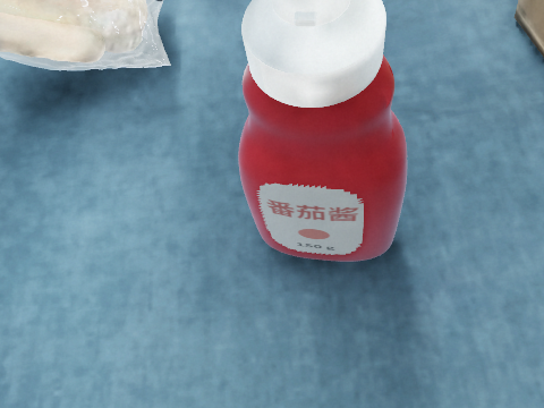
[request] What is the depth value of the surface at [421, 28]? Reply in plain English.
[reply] Along the camera's viewing axis, the surface at [421, 28] is 33.8 cm out.
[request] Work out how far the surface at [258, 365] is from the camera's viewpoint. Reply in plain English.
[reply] The surface at [258, 365] is at a depth of 25.2 cm.
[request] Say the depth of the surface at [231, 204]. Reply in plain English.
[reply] Relative to the camera, the surface at [231, 204] sits at a depth of 29.5 cm.
